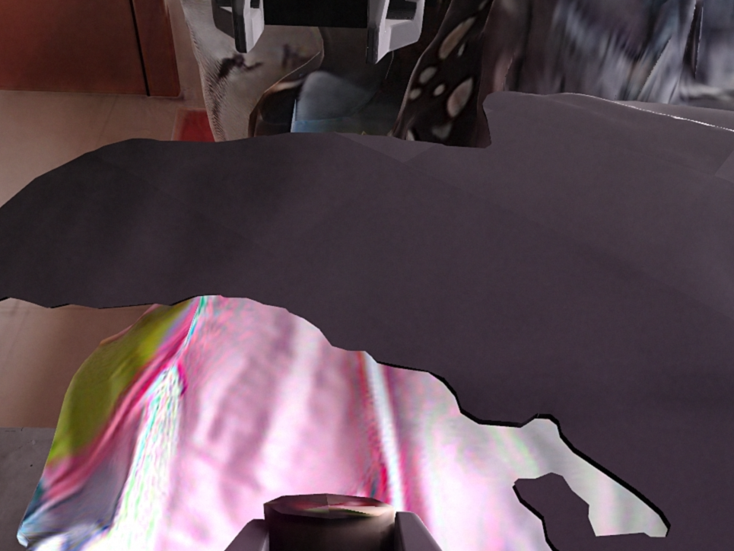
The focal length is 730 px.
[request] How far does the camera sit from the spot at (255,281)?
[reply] 28.0 centimetres.
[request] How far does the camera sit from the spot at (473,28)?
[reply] 71.3 centimetres.
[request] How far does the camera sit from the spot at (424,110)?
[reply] 72.4 centimetres.
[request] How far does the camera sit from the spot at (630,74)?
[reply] 57.5 centimetres.
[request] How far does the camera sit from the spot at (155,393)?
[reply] 30.2 centimetres.
